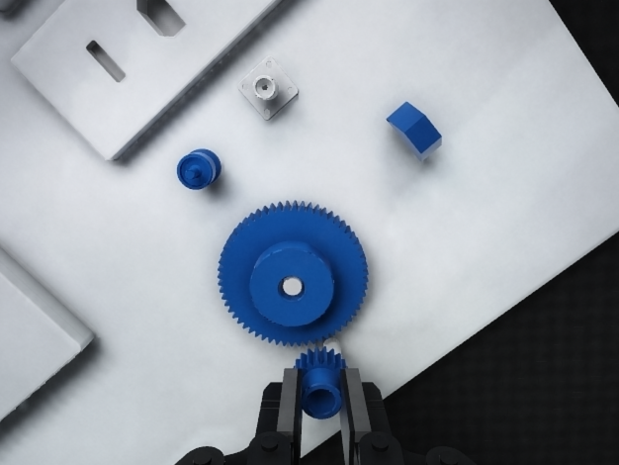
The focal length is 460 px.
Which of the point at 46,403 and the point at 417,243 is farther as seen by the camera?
the point at 46,403

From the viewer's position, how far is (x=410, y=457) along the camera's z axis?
0.13 m

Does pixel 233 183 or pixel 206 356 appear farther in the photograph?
pixel 206 356

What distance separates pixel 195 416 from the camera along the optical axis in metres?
0.22

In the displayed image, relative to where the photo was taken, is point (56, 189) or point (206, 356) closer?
point (56, 189)

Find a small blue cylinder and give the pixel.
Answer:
(195,171)

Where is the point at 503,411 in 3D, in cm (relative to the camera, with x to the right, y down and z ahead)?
(9.6, 8.8, 22.7)

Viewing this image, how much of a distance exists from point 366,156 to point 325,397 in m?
0.10

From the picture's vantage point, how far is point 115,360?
0.21m

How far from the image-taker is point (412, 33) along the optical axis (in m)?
0.17

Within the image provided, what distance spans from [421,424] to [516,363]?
0.182 feet

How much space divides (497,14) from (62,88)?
0.17 m

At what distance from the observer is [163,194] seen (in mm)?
192

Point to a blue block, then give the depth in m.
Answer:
[413,123], 0.159 m

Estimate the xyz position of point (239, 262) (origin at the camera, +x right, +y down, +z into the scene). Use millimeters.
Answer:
(-29, 12, 189)

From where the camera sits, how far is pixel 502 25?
6.84 inches

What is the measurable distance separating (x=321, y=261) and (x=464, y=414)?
0.387 feet

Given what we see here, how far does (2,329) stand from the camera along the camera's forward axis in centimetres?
19.4

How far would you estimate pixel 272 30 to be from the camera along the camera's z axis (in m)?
0.17
